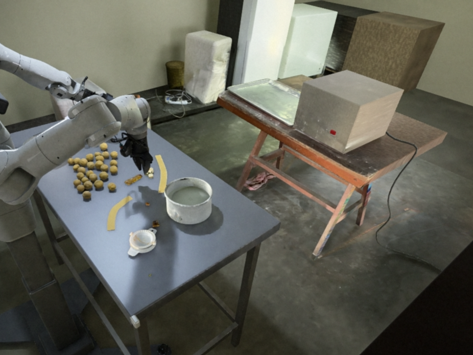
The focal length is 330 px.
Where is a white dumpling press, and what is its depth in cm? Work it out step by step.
Position in the image: (138, 241)
Endpoints: (129, 241), (156, 242)
Apparent size = sqrt((156 - 129)^2 + (242 - 241)^2) = 27 px
True size ≈ 9.0 cm
Distance from the camera = focal length * true size / apparent size = 330 * 9.0 / 27 = 110.0 cm
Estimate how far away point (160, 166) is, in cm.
151.3
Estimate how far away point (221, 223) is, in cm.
124.5
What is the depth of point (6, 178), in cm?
84.9
